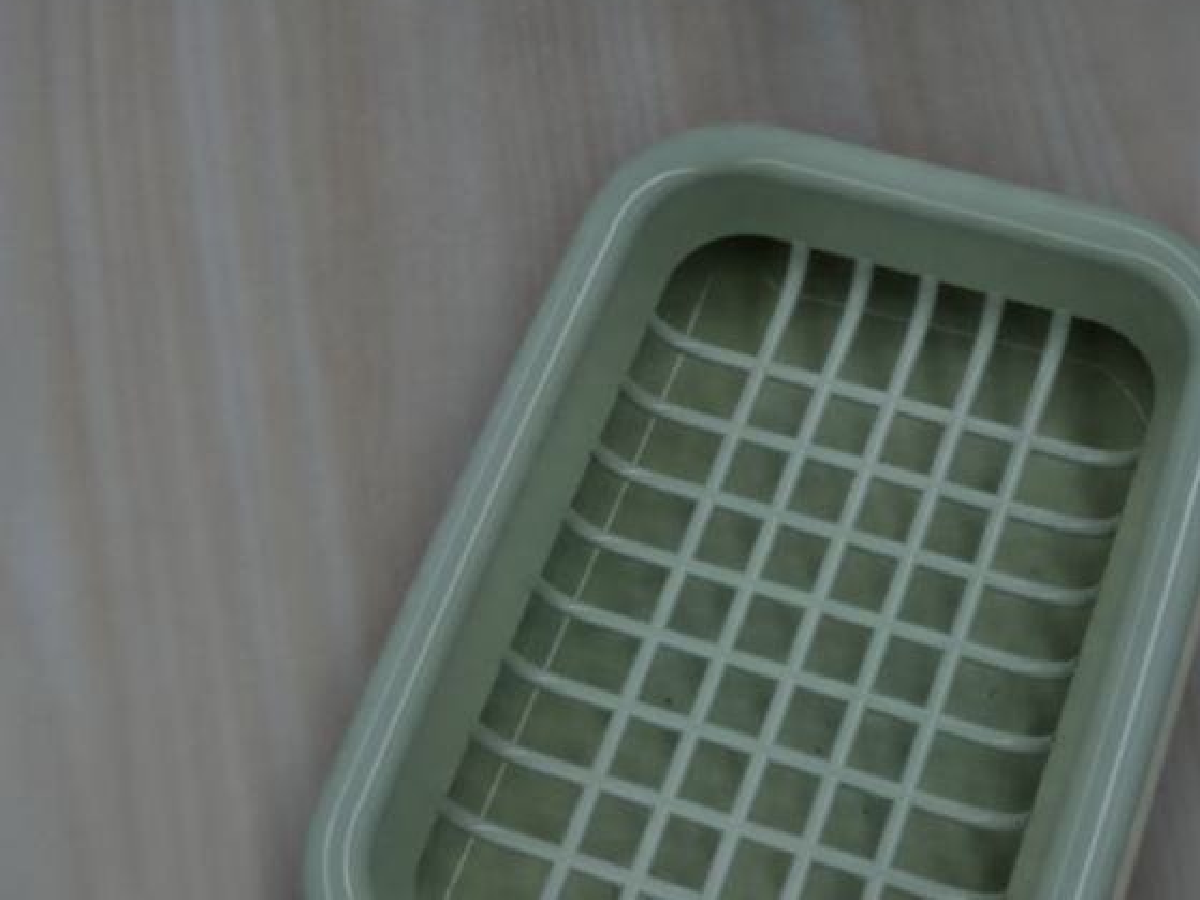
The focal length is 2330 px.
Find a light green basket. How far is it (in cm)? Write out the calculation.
Pixel: (954, 233)
Endpoints: (453, 490), (1189, 674)
Span in the image = sqrt((1189 - 453)**2 + (674 - 490)**2) = 759 px
Real span ~ 8.7 cm
Depth = focal length * real span / span in the image = 2330 * 8.7 / 759 = 26.7 cm
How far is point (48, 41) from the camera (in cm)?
35.7
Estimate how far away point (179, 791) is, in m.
0.295
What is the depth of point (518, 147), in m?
0.340
